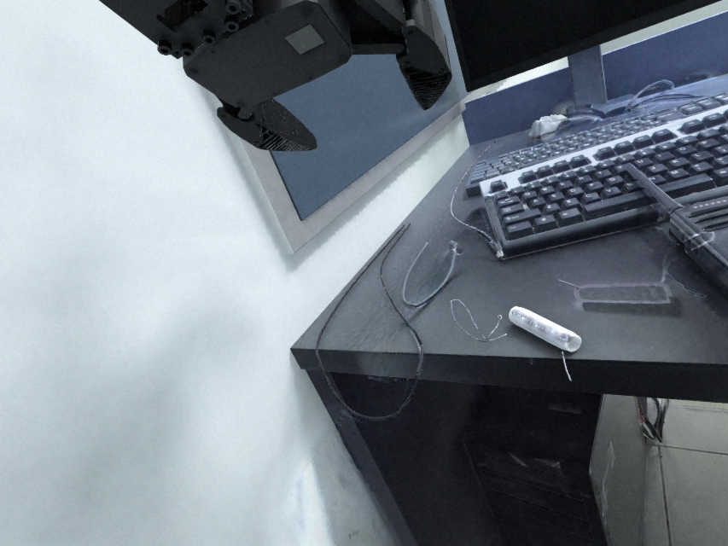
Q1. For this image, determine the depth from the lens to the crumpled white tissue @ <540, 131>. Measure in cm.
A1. About 83.7cm.

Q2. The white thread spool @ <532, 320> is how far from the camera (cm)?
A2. About 31.6cm.

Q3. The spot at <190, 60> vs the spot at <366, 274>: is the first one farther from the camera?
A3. Nope.

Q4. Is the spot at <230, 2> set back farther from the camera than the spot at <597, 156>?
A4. Nope.

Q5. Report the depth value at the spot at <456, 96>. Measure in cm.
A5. About 92.6cm.

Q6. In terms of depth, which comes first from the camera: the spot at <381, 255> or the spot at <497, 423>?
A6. The spot at <381, 255>.

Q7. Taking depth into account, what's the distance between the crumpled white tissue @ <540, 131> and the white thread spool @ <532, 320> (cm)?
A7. About 65.7cm.

